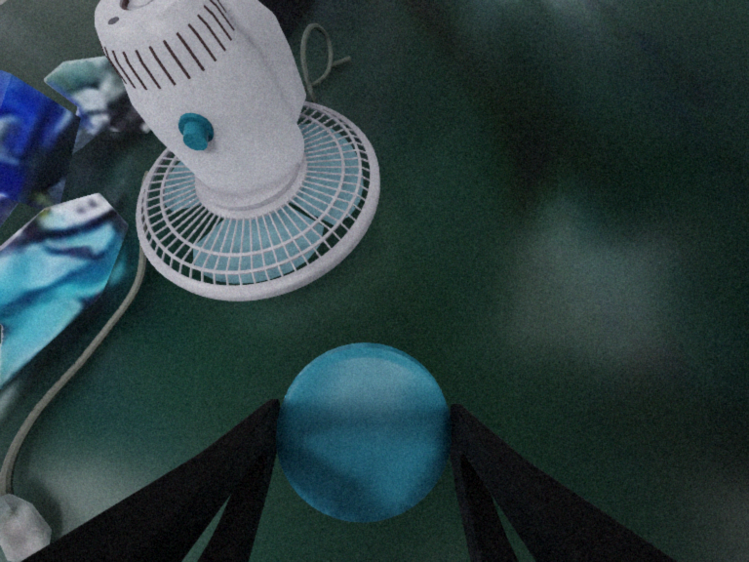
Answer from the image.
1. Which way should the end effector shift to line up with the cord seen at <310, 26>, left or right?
I'd say left.
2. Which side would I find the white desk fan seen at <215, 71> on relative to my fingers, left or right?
Going by the photo, left.
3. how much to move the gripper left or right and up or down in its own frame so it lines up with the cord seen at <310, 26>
The gripper should go 65mm to the left and 226mm up.
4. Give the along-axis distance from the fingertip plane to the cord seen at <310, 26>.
335mm from the fingertips.
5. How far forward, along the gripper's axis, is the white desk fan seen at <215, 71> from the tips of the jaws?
Looks like 125mm.
